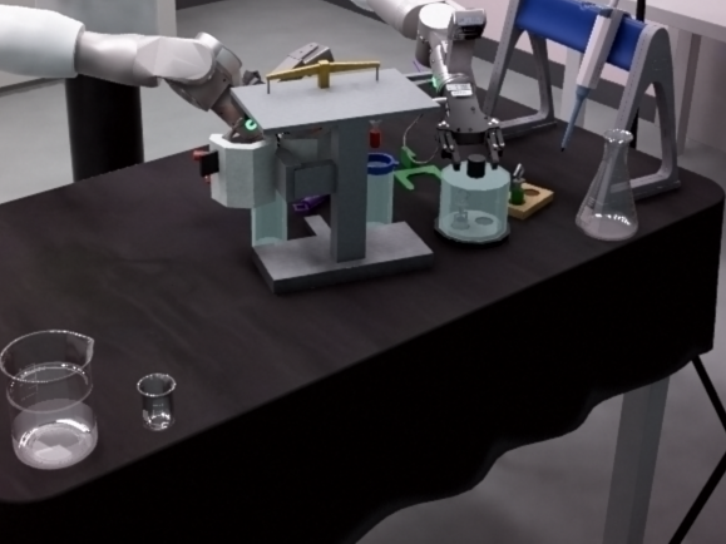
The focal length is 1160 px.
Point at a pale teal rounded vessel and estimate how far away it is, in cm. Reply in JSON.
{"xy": [484, 199], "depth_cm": 154.4}
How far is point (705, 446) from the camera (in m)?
2.369
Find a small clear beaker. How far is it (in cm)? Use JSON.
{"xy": [156, 402], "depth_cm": 119.7}
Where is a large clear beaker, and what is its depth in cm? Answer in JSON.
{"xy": [59, 438], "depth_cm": 114.4}
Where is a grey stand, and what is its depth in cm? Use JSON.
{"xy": [344, 127], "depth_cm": 141.6}
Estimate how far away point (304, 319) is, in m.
1.416
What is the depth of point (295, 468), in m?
1.317
